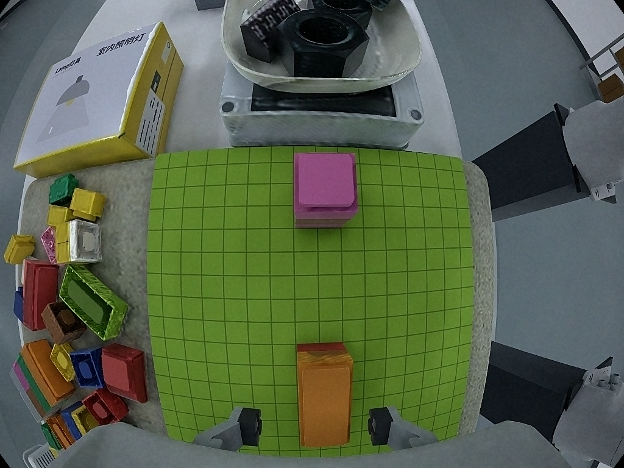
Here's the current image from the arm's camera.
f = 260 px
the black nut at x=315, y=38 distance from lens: 15.2 centimetres
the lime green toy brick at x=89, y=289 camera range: 15.6 centimetres
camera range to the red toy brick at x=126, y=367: 14.3 centimetres
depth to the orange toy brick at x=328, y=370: 13.1 centimetres
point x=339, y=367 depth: 13.3 centimetres
